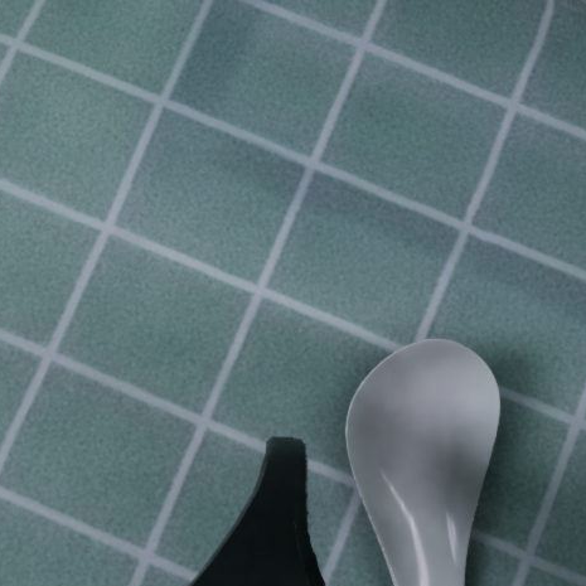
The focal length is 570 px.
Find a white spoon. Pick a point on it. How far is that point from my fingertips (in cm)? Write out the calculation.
Where the fingertips would meet: pixel (461, 477), depth ≈ 11.4 cm
White spoon: pixel (429, 451), depth ≈ 15.2 cm
Forward = object depth − fingertip depth = 15.2 − 11.4 = 3.8 cm
Right of the fingertips ≈ 0.5 cm
Down from the fingertips ≈ 0.5 cm
Straight-line distance = √(forward² + right² + down²) = √(3.8² + 0.5² + 0.5²) = 3.9 cm
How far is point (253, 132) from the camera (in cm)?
16.3
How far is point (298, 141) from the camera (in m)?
0.163
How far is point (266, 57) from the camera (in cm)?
16.5
